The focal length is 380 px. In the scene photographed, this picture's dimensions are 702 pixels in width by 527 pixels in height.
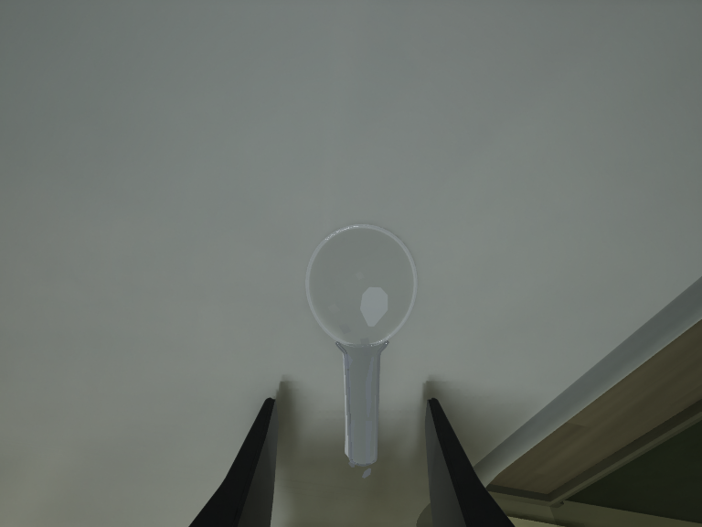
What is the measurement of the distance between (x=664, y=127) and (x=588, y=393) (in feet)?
0.33

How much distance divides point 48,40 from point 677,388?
5.939 ft

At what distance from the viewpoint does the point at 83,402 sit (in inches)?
5.44

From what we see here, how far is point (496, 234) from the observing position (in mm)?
96

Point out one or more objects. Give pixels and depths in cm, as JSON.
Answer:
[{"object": "clear plastic spoon", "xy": [339, 284], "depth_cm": 10.3}]

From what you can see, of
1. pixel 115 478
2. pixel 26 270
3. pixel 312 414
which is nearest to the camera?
pixel 26 270

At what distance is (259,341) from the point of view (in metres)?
0.12

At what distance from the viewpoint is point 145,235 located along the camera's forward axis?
3.75 inches

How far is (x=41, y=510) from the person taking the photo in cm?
19.6

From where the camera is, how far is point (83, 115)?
78 millimetres

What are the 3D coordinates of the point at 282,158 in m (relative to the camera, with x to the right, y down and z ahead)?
(-0.015, -0.023, 0.083)

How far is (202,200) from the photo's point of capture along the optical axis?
9.0cm

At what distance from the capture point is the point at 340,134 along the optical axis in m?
0.08

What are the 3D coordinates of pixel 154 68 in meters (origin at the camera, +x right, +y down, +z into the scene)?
(-0.037, -0.037, 0.073)

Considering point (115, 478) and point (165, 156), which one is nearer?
point (165, 156)

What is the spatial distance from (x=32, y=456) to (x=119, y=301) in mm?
111

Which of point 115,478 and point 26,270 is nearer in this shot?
point 26,270

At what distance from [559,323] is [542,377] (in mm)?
26
